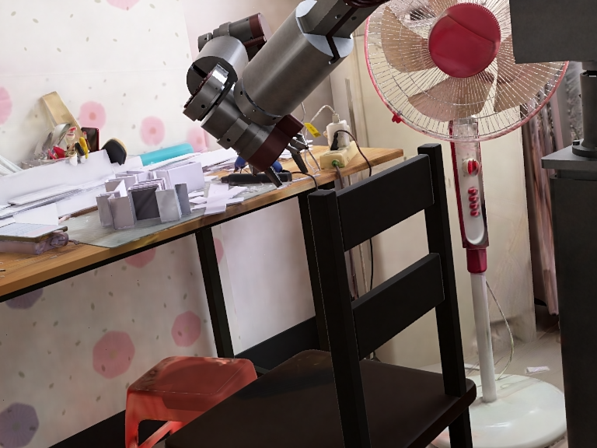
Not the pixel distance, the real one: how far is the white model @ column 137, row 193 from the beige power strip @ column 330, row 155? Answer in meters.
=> About 0.45 metres.
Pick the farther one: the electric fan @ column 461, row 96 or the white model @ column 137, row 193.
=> The electric fan.
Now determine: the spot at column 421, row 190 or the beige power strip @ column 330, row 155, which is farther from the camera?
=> The beige power strip @ column 330, row 155.
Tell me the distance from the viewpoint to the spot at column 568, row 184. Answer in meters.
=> About 1.22 metres.
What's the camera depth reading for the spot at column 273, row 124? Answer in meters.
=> About 1.08 metres.
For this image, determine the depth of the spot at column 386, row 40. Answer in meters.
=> About 1.85 metres.
